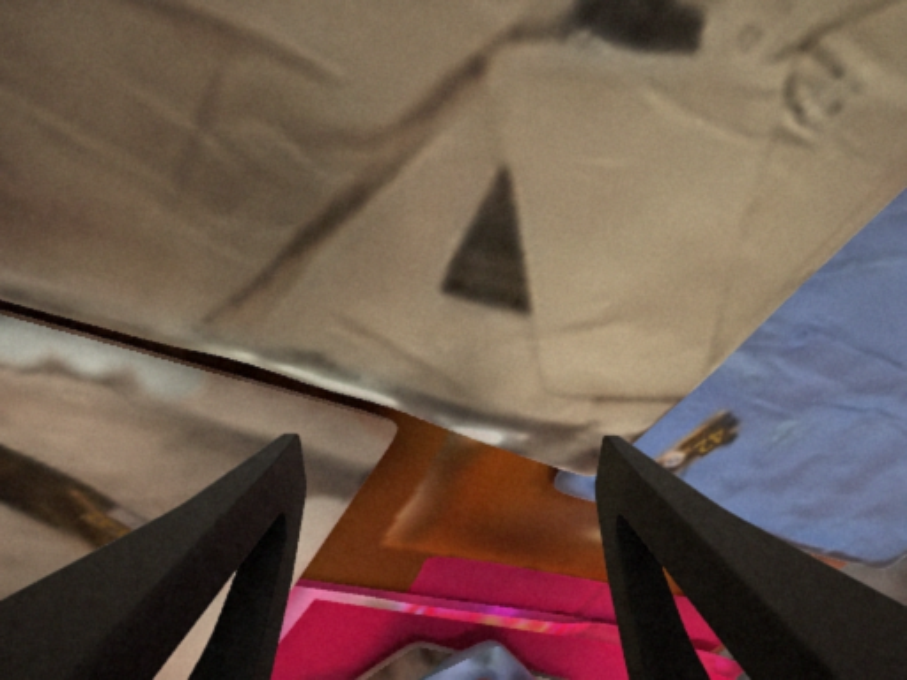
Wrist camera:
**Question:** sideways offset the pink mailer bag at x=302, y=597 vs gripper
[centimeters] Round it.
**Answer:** Left: 8 cm

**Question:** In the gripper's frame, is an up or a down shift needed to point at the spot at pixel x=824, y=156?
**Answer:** Up

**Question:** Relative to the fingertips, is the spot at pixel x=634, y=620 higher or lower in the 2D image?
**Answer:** Lower

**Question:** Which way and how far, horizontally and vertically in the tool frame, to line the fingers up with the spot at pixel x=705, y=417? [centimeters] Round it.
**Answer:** Right: 11 cm and down: 9 cm

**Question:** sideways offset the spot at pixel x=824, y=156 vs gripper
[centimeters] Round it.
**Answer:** Right: 10 cm

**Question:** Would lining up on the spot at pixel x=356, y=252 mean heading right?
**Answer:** Nope

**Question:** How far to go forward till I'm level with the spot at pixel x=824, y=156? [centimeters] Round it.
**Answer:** 8 cm

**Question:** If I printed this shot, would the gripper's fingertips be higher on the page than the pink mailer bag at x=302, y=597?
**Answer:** Yep

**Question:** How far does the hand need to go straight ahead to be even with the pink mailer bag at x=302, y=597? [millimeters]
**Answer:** 123 mm

